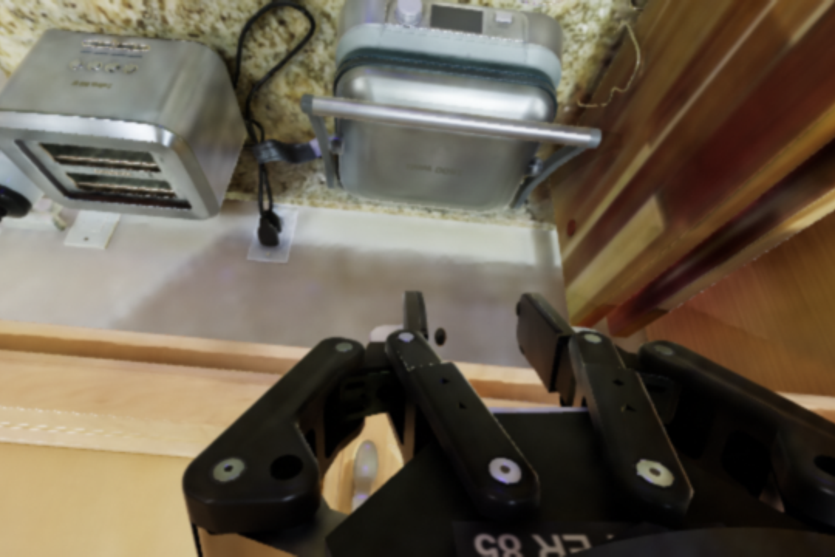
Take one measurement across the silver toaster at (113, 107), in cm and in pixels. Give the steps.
Actual size ≈ 24.7 cm
Endpoints: (105, 211), (119, 35)
Size in the image = sqrt((119 - 105)^2 + (211 - 35)^2) = 177 px
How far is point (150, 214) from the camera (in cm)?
66.0
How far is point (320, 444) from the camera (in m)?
0.104
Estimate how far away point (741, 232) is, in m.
0.432
